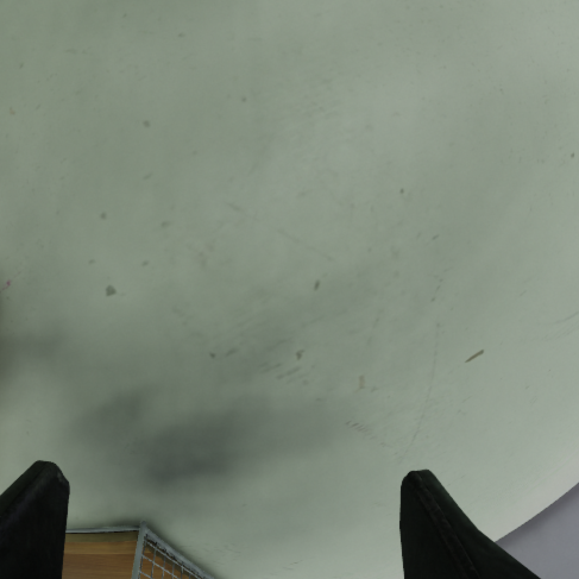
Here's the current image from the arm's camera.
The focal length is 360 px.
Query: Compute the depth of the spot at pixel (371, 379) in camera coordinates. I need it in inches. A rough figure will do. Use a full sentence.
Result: The camera is separated from the spot at pixel (371, 379) by 7 inches.
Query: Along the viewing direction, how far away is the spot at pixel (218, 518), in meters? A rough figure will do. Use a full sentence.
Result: From where the picture was taken, the spot at pixel (218, 518) is about 0.20 meters away.
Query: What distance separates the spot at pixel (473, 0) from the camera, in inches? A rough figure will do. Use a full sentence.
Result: In this image, the depth of the spot at pixel (473, 0) is roughly 4 inches.
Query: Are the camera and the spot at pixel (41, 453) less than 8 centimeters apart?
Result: Nope
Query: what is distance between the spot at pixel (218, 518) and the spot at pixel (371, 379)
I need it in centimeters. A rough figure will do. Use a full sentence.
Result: Measured point to point, the spot at pixel (218, 518) and the spot at pixel (371, 379) are 14 centimeters apart.
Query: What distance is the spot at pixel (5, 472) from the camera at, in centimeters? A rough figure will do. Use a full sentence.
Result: From the lens, the spot at pixel (5, 472) is about 17 centimeters away.
